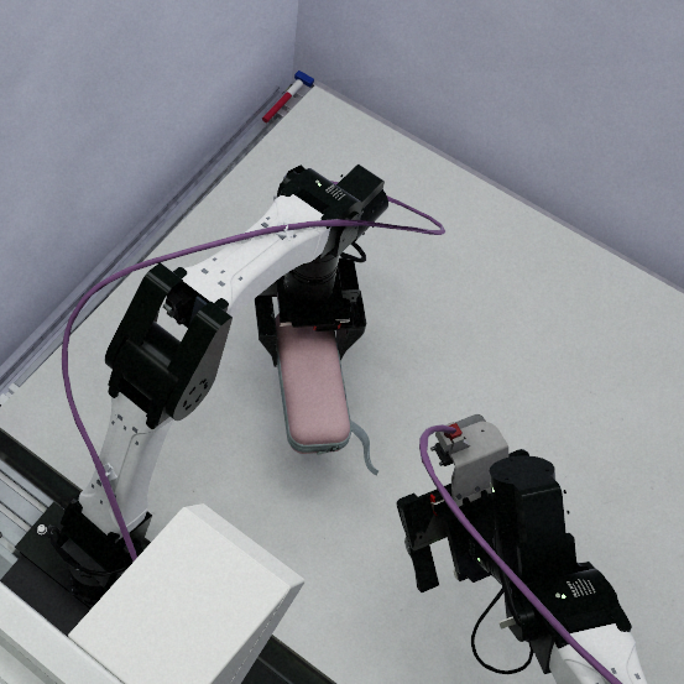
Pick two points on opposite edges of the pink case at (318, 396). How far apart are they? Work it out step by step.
True size ≈ 7.4 cm
Opposite edges: (283, 408), (344, 389)
Size in pixels = √((344 − 283)² + (408 − 389)²) = 64 px
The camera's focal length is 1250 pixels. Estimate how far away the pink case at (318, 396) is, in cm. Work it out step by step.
Distance from the camera = focal length × true size ÷ size in pixels = 1250 × 7.4 ÷ 64 = 144.5 cm
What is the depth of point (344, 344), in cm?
146.5
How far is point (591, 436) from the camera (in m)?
1.562
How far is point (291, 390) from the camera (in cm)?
143.5
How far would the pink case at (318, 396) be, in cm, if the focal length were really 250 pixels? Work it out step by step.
Distance from the camera = focal length × true size ÷ size in pixels = 250 × 7.4 ÷ 64 = 28.9 cm
